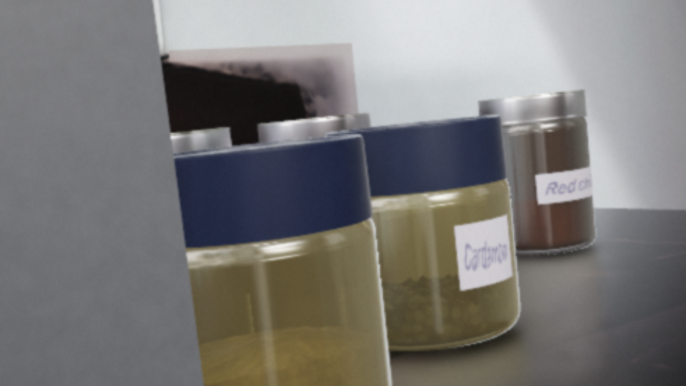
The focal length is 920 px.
- Guess how far the point at 28,272 is from the lens. No need to be exact. Spell it out.
- Nineteen centimetres.
- If you measured from the camera, would the point at 553,116 or the point at 653,372 be closer?
- The point at 653,372.
- Can you tell if the point at 59,49 is more than 30 centimetres away from the camera? Return a boolean.
- False
- At what distance from the camera does the point at 460,183 appear? No need to be exact. Spell it out.
- Forty-two centimetres.
- Which is nearer to us in this shot, the point at 660,221 or the point at 45,112?
- The point at 45,112.
- Find the distance between the point at 59,49 and the point at 653,372. No need to be exact. Spell it out.
- Twenty-seven centimetres.
